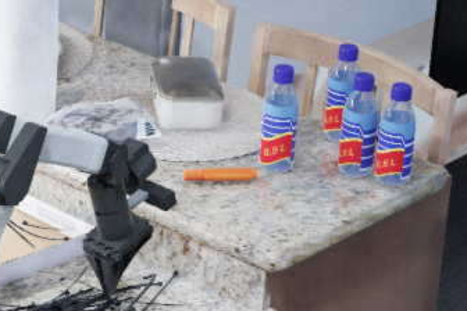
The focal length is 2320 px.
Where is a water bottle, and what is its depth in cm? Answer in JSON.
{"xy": [389, 143], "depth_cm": 397.7}
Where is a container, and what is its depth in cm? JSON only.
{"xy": [186, 86], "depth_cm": 414.8}
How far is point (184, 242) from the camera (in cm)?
390.2
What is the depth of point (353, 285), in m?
4.034
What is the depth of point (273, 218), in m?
3.882
